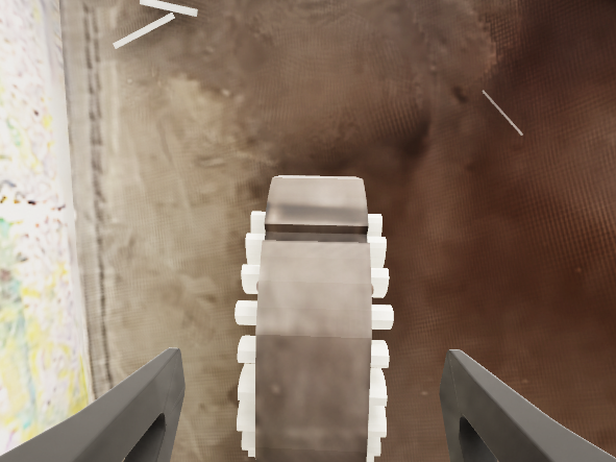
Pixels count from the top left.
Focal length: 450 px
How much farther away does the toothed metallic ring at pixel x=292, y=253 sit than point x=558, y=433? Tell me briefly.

The toothed metallic ring at pixel x=292, y=253 is farther by 0.040 m.

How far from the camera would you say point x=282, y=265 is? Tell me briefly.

Somewhere near 0.109 m.

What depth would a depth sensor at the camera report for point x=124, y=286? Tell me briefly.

That's 0.206 m.

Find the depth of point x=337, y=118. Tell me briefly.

Roughly 0.194 m from the viewpoint.

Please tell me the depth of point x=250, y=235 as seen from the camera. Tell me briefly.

I'd say 0.125 m.

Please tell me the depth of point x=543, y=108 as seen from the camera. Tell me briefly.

Looks like 0.191 m.

